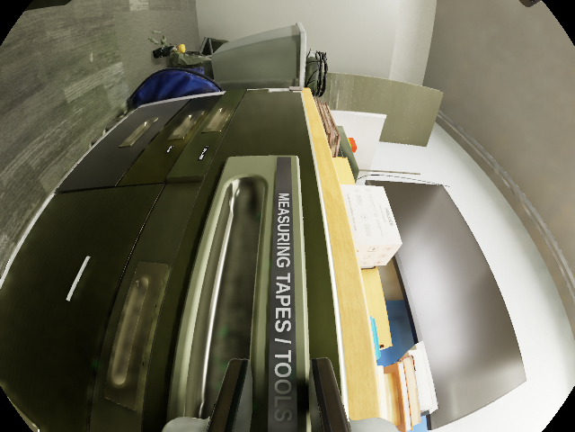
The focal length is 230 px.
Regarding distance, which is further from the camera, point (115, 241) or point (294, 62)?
point (294, 62)

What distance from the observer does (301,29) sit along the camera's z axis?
788mm

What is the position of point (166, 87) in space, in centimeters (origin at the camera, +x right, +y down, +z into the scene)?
(-53.3, -56.5, 80.8)

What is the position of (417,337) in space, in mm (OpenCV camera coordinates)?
(540, 503, 759)

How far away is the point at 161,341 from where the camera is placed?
0.079 meters

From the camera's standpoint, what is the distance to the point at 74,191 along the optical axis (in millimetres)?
417

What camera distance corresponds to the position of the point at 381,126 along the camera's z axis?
4.534 ft

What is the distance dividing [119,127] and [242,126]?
2.565 feet

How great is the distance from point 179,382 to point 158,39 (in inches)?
70.79

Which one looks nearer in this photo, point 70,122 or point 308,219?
point 308,219

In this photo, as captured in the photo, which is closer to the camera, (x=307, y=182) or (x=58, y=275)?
(x=307, y=182)

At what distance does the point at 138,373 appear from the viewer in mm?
180

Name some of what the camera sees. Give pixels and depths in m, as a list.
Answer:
- thick book (425, 406): 0.302 m
- orange book (405, 410): 0.294 m

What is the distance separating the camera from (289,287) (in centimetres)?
9.4

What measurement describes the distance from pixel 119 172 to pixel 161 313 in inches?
20.86

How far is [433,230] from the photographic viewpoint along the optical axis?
3.774 ft

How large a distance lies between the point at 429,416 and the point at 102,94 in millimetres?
1955

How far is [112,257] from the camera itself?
0.950ft
